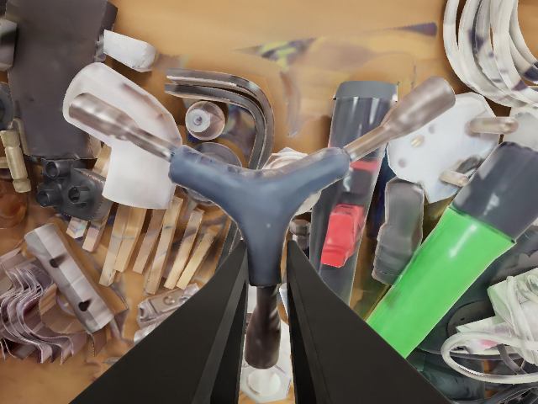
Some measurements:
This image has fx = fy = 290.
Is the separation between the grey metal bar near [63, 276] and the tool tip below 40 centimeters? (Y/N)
Y
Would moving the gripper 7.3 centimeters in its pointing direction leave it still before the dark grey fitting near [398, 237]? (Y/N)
N
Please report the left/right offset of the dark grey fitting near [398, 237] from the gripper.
7.1 centimeters to the right
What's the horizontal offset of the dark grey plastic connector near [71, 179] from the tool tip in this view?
11.4 centimeters to the left
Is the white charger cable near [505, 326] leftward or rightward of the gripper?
right
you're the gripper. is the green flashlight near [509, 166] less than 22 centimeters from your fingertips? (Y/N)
Y
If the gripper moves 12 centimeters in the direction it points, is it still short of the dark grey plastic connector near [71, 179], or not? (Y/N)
N
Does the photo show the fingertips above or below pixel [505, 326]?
above
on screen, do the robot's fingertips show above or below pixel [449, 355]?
above
